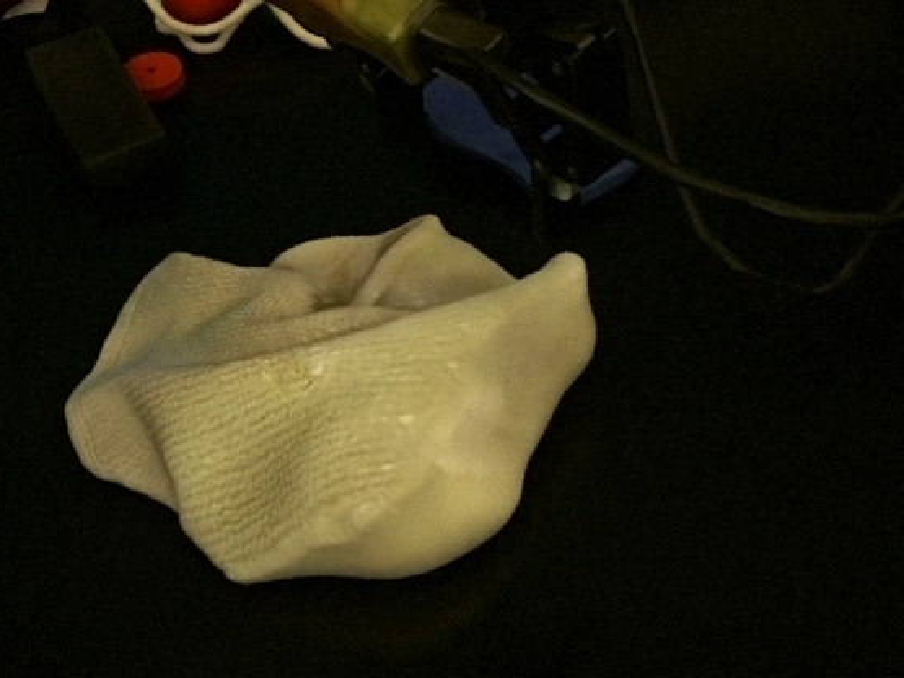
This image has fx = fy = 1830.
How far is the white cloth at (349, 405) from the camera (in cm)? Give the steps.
True size ≈ 24.0 cm
Opposite edges: (73, 448), (583, 370)
Size in pixels = √((583 − 73)² + (448 − 370)²) = 516 px
Depth = focal length × true size ÷ size in pixels = 1830 × 24.0 ÷ 516 = 85.1 cm
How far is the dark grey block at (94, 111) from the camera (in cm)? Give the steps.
True size ≈ 5.0 cm
Opposite edges: (60, 130), (138, 88)
Size in pixels = √((138 − 60)² + (130 − 88)²) = 89 px
Depth = focal length × true size ÷ size in pixels = 1830 × 5.0 ÷ 89 = 102.8 cm
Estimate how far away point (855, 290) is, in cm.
89.0
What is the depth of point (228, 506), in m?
0.80
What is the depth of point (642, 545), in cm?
79.3
